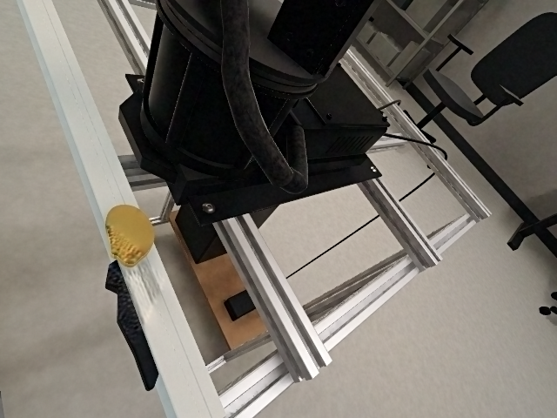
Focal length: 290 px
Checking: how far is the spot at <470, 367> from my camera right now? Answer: 128.7 cm
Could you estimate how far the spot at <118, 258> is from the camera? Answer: 14.6 cm
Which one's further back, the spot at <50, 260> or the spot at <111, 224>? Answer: The spot at <50, 260>
